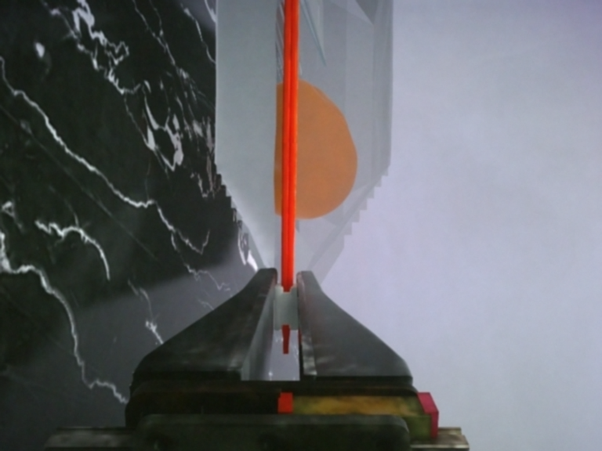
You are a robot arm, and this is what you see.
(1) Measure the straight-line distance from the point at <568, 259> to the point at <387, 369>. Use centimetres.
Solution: 48.9 cm
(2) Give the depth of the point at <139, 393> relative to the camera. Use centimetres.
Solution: 10.8 cm
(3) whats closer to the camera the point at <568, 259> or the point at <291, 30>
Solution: The point at <291, 30>
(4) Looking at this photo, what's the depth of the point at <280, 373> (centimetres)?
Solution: 42.2 cm
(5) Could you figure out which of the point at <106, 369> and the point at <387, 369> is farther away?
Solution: The point at <106, 369>
